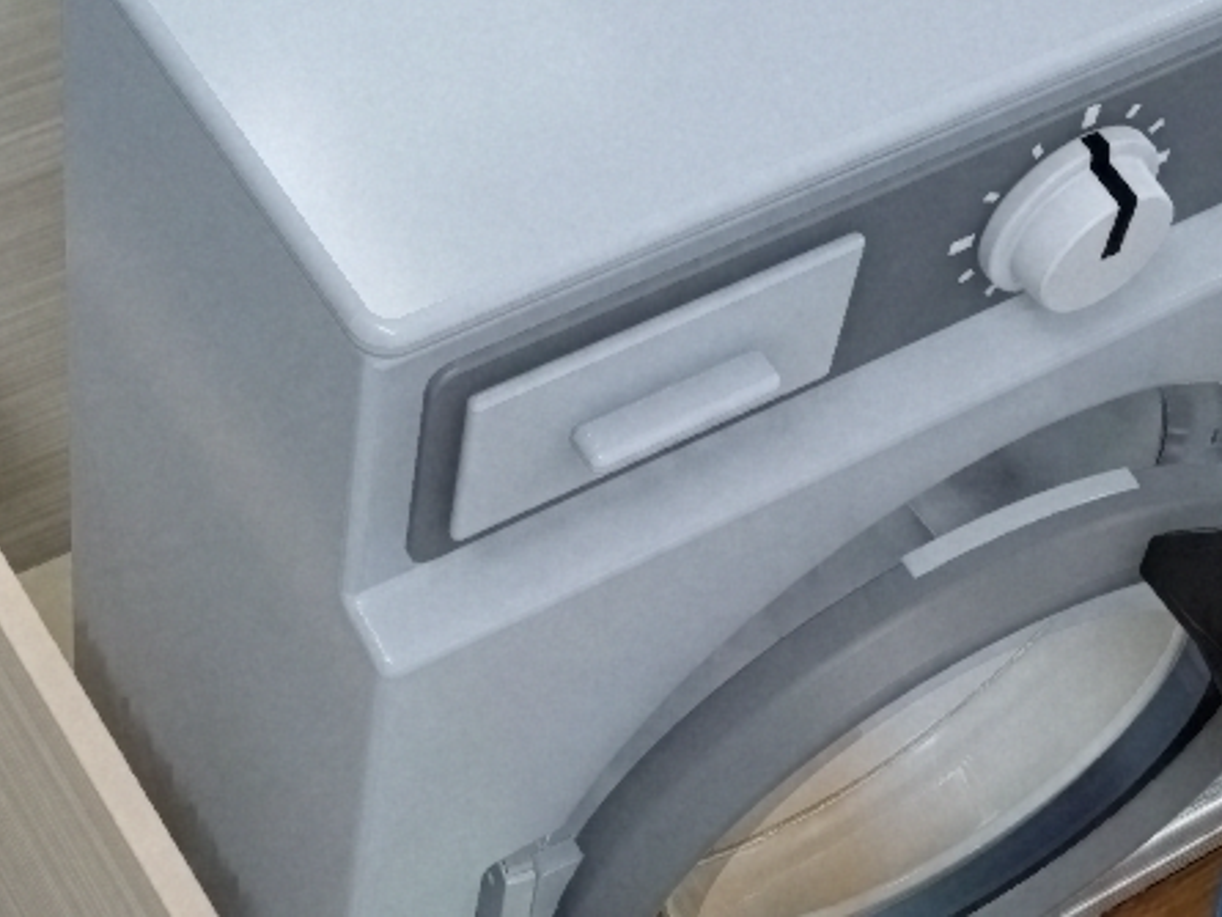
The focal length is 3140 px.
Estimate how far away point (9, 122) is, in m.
1.072
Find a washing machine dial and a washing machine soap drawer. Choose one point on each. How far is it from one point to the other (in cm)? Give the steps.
Washing machine dial: pixel (1080, 218), depth ≈ 71.3 cm
Washing machine soap drawer: pixel (536, 443), depth ≈ 66.6 cm
Difference across the image ≈ 13.0 cm
Depth difference = 71.3 - 66.6 = 4.7 cm
Total distance = sqrt(difference across the image^2 + depth difference^2) = sqrt(13.0^2 + 4.7^2) = 13.8 cm
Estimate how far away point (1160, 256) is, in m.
0.788
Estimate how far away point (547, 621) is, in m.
0.706
